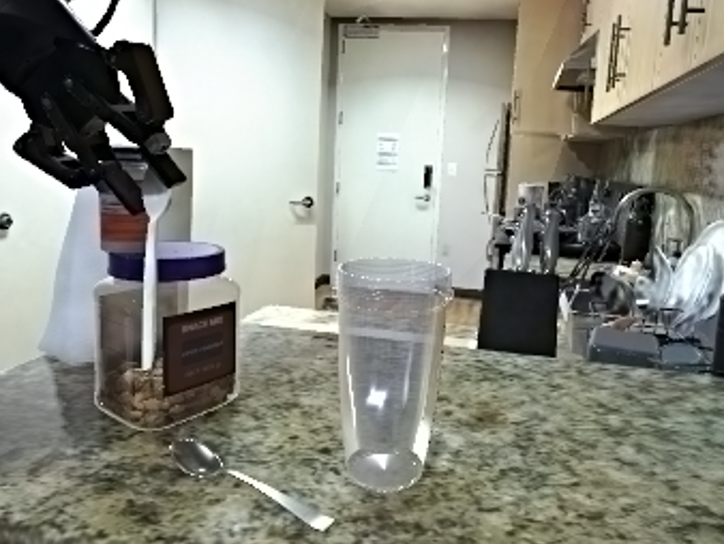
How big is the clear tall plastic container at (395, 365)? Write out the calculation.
Actual size ≈ 20.5 cm
Opposite edges: (393, 257), (393, 492)
Apparent size = 492 - 257 = 235 px
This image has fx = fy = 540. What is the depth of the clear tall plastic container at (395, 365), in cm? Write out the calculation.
Distance from the camera = focal length * actual size / apparent size = 540 * 20.5 / 235 = 47.1 cm
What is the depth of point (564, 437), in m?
0.575
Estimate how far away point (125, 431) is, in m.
0.538
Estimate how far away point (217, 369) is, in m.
0.580
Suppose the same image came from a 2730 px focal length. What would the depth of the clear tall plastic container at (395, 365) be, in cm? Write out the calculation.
Distance from the camera = focal length * actual size / apparent size = 2730 * 20.5 / 235 = 238.1 cm
